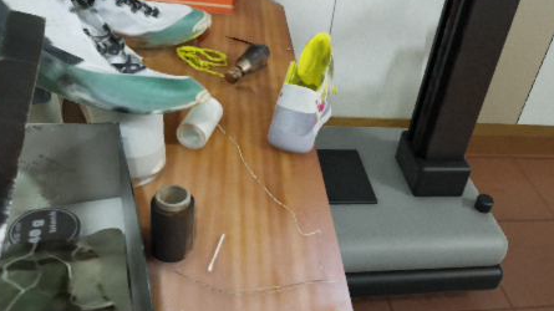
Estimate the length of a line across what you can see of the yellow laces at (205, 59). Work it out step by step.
Real span ≈ 9.5 cm
Endpoints: (175, 49), (226, 66)
Apparent span = √((226 - 175)² + (66 - 49)²) = 54 px
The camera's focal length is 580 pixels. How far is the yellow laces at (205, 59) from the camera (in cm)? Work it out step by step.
Distance from the camera = focal length × real span / apparent span = 580 × 9.5 / 54 = 102.0 cm
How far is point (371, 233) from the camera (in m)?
1.219
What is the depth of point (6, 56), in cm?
46.8
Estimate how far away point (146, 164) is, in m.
0.721
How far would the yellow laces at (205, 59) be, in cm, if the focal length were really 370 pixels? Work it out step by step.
Distance from the camera = focal length × real span / apparent span = 370 × 9.5 / 54 = 65.1 cm
